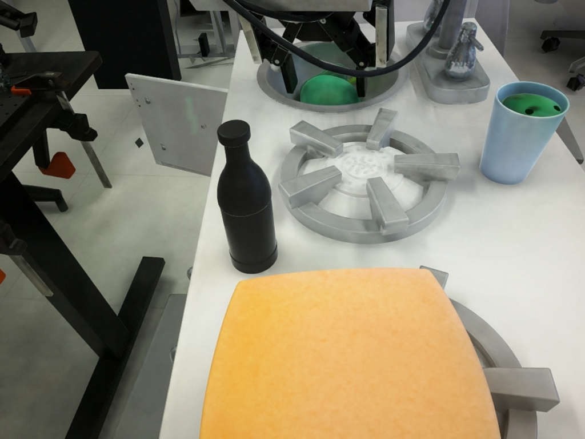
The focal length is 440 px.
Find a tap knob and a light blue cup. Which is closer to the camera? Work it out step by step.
Tap knob: pixel (465, 59), depth ~ 41.6 cm
Light blue cup: pixel (513, 165), depth ~ 33.2 cm
Comparison: 33.2 < 41.6
Closer: light blue cup
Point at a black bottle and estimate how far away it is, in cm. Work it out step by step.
Position in the image: (251, 204)
Endpoints: (217, 199), (271, 193)
Size in the image = sqrt((271 - 217)**2 + (199 - 193)**2) = 54 px
Real size ~ 3.3 cm
Depth = focal length * real size / size in the image = 440 * 3.3 / 54 = 26.9 cm
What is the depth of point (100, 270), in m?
1.460
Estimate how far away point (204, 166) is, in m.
0.794
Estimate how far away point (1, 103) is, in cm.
74.5
